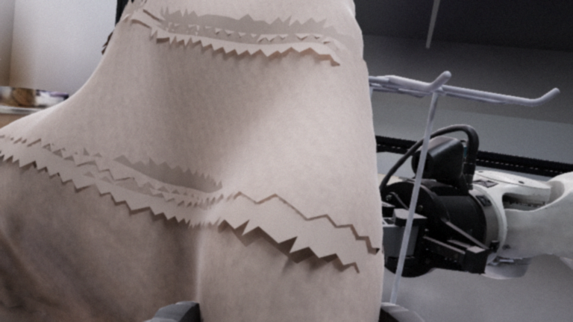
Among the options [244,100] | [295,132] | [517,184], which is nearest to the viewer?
[295,132]

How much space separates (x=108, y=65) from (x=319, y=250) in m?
0.11

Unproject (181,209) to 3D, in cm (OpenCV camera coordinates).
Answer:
(-3.5, 1.6, 15.2)

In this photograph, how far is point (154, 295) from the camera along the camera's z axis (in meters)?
0.16

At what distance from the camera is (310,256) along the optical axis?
0.296ft

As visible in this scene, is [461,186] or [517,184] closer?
[461,186]

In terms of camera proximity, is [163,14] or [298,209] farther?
[163,14]

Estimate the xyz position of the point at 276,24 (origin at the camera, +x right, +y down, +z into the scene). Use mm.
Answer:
(-3, -46, 154)

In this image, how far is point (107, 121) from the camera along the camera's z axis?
0.511 feet

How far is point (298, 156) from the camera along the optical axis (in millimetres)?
102

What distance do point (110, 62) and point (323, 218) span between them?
0.11 m

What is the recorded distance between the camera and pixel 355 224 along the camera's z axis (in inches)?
3.70

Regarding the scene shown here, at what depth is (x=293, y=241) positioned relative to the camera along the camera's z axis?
0.299 feet

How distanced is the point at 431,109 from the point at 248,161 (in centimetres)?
19.4

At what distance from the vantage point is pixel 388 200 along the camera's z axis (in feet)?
1.29

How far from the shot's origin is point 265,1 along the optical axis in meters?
0.17

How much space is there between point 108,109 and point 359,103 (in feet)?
0.28
